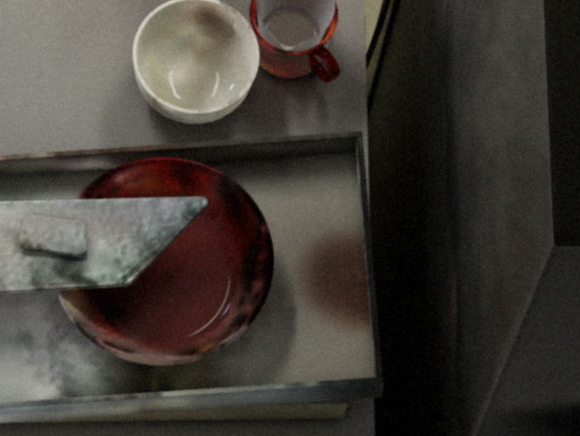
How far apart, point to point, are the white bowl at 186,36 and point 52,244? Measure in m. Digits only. 0.3
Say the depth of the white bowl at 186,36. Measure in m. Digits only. 4.7
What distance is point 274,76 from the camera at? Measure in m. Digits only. 4.7
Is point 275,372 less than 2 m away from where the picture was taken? No
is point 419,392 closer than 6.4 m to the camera Yes
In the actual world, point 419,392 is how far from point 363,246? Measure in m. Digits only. 0.3
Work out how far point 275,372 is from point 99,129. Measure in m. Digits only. 0.3
